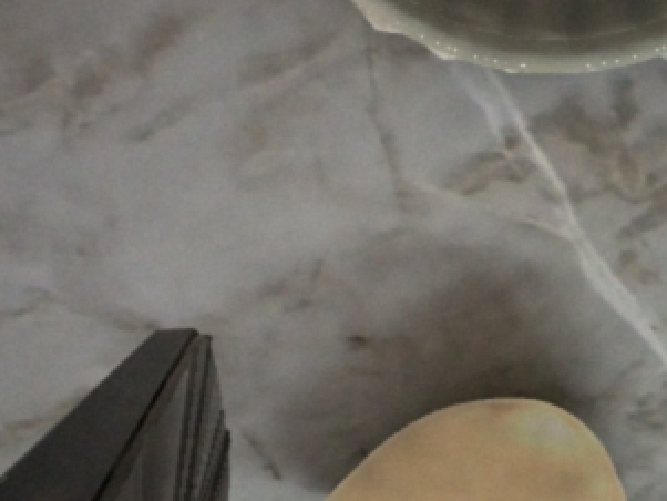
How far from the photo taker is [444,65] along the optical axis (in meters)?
0.24

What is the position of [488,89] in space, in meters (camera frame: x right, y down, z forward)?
(0.032, -0.033, 0.241)

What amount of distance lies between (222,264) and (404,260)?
0.04m

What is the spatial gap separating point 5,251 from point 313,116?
0.08 meters

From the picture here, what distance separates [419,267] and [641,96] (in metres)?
0.06

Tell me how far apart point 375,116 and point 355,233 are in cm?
2.8

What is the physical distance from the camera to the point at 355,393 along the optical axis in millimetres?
282

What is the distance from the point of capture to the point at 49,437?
3.00 inches

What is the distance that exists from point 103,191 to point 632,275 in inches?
4.64

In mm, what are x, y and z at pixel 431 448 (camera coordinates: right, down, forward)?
(21, 42, 246)

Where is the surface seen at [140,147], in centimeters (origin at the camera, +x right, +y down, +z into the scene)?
(-4.0, -2.2, 25.6)

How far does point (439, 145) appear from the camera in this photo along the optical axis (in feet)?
0.81

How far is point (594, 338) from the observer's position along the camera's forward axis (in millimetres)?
268

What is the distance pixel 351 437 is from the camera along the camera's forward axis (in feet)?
0.95

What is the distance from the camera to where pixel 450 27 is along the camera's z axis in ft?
0.54

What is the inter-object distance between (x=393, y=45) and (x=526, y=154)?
0.04 meters

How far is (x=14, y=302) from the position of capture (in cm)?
27.9

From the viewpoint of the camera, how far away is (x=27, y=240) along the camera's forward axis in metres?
0.27
